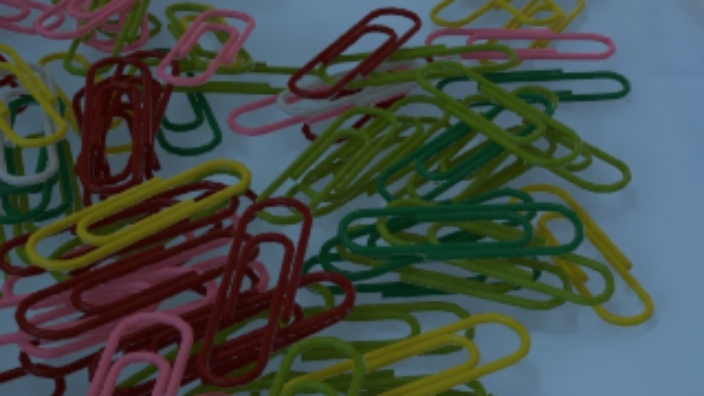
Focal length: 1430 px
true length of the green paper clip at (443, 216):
2.8cm.
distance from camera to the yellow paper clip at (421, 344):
15.0cm.
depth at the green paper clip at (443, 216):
16.3cm.
